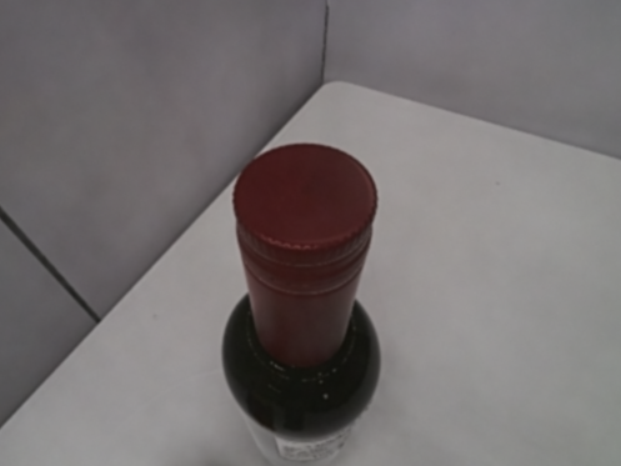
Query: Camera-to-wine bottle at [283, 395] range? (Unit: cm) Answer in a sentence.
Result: The depth of the wine bottle at [283, 395] is 12.5 cm.
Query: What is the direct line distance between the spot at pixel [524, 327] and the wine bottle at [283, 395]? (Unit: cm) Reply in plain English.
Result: Straight-line distance, the spot at pixel [524, 327] to the wine bottle at [283, 395]: 25.5 cm.
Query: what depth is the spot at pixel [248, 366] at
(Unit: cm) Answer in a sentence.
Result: Along the camera's viewing axis, the spot at pixel [248, 366] is 12.9 cm out.
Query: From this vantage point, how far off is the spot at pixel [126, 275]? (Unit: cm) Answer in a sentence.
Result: The image puts the spot at pixel [126, 275] at a depth of 30.8 cm.
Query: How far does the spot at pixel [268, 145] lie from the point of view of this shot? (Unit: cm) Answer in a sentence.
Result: The image puts the spot at pixel [268, 145] at a depth of 43.1 cm.
